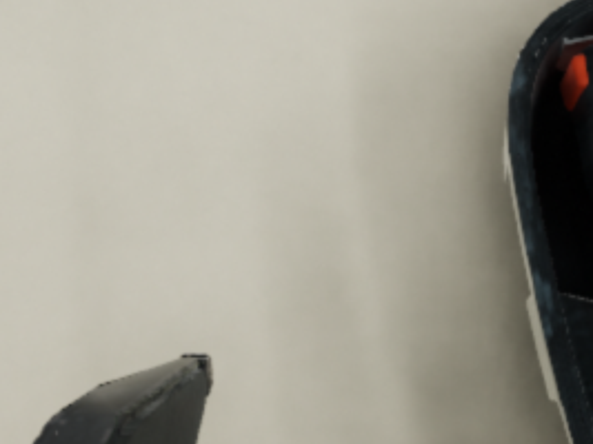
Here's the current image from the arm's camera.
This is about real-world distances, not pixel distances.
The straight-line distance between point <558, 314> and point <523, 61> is five centimetres.
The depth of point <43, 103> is nineteen centimetres.
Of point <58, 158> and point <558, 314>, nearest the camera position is point <558, 314>.
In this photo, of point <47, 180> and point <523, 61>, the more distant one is point <47, 180>.
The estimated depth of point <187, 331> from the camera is eighteen centimetres.
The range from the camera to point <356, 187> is eighteen centimetres.
